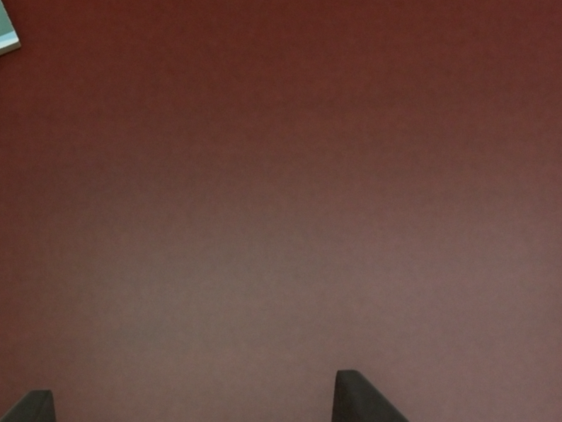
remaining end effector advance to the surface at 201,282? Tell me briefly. 5.3 centimeters.
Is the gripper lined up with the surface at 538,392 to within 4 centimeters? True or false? False
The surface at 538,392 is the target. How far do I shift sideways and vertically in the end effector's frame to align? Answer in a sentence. Go 6.7 centimeters right and 3.1 centimeters down.
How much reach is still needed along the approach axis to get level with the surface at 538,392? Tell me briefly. Close to 3.5 centimeters.
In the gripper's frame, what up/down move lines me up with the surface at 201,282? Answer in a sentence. You'd move 1.5 centimeters down.
